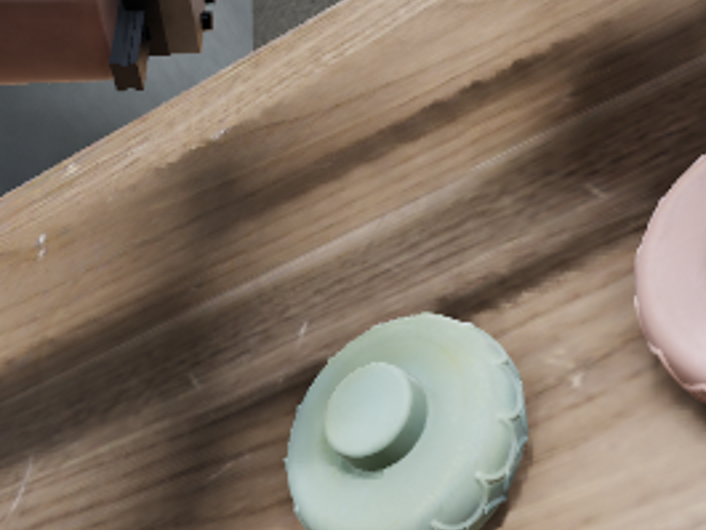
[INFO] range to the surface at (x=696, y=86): 298 millimeters
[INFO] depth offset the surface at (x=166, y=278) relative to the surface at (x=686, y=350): 146 millimeters
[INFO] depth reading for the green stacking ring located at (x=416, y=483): 261 millimeters
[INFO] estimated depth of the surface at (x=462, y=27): 366 millimeters
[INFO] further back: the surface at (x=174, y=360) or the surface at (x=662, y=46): the surface at (x=174, y=360)
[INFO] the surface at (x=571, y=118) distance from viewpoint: 318 millimeters
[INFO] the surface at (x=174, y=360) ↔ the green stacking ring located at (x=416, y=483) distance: 124 millimeters
